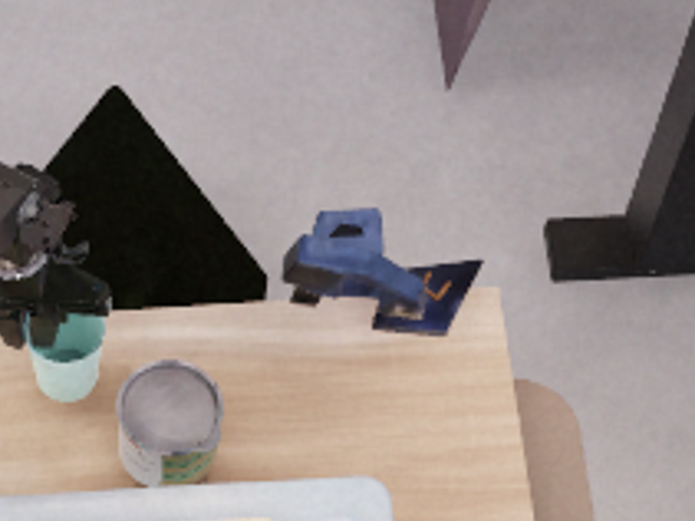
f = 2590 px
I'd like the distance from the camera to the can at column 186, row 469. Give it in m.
About 1.61 m from the camera.
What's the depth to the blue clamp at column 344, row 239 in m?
1.65 m.
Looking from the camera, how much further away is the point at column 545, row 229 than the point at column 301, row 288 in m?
My estimate is 0.88 m.
